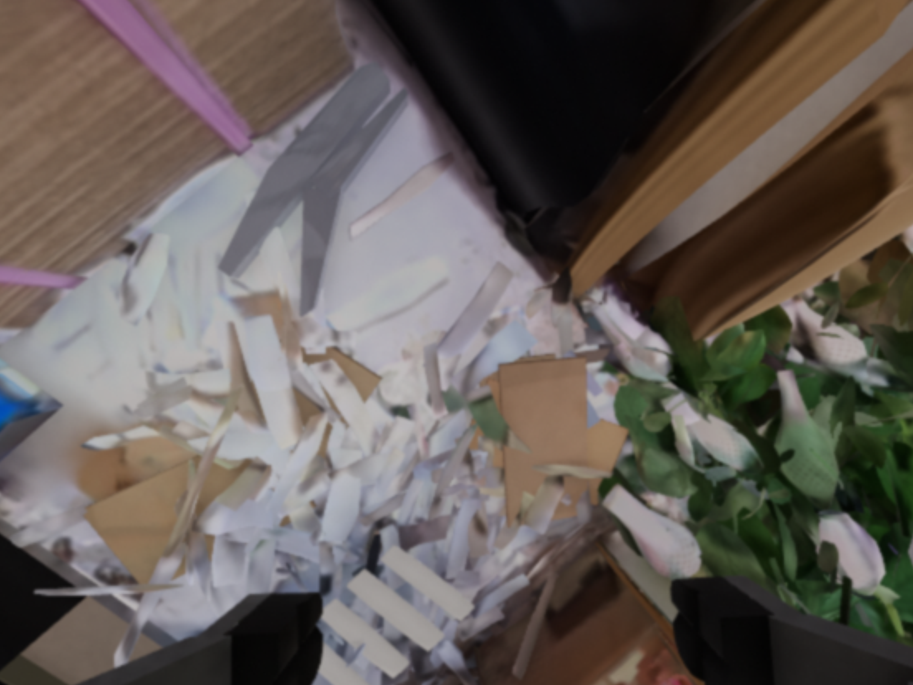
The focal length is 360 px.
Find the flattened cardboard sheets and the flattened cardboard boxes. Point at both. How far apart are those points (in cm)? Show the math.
Flattened cardboard sheets: at (898, 171), depth: about 11.0 cm
Flattened cardboard boxes: at (702, 121), depth: about 11.0 cm
Difference across the image: about 6.1 cm
Depth difference = 11.0 - 11.0 = 0.0 cm
Total distance = sqrt(difference across the image^2 + depth difference^2) = sqrt(6.1^2 + 0.0^2) = 6.1 cm
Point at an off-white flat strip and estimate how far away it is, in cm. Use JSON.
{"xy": [364, 589], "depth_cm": 25.3}
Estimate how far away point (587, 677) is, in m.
0.235
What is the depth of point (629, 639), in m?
0.237
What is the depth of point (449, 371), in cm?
26.6
